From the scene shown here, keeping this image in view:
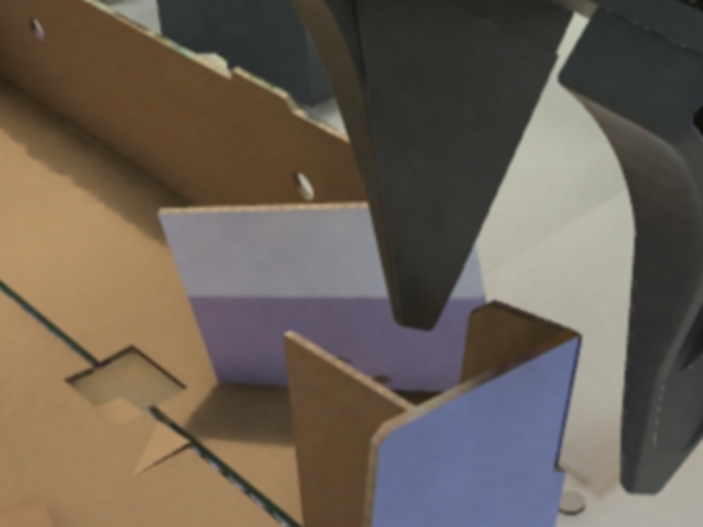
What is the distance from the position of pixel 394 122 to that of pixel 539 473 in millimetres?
95

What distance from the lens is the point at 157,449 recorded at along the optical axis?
50.5 centimetres

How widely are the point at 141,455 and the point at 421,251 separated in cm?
21.1

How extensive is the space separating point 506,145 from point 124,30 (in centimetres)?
29.8

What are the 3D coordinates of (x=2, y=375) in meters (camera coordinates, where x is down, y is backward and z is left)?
(0.041, -0.546, 0.128)

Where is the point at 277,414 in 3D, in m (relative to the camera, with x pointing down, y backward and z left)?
(0.053, -0.516, 0.026)

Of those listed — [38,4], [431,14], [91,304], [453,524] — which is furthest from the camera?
[38,4]

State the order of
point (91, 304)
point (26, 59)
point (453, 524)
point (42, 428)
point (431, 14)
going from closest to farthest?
1. point (431, 14)
2. point (453, 524)
3. point (42, 428)
4. point (91, 304)
5. point (26, 59)

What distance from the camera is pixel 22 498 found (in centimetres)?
48.4

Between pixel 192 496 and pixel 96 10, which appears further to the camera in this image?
pixel 96 10

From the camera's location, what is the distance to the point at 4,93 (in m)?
0.735

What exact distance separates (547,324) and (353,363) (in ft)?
0.625

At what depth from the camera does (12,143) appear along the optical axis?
69.3 cm

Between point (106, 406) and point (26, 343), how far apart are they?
51 mm

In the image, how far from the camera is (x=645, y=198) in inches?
9.10

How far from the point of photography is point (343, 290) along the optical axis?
490 mm

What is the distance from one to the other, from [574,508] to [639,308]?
30.9 cm

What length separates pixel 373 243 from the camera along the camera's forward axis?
47.3cm

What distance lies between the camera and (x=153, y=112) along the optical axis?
614mm

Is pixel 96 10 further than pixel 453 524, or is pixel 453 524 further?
pixel 96 10

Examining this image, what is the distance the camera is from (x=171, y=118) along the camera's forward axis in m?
0.602

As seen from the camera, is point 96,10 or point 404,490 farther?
point 96,10

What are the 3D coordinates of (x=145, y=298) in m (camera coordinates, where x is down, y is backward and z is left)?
(0.014, -0.581, 0.081)
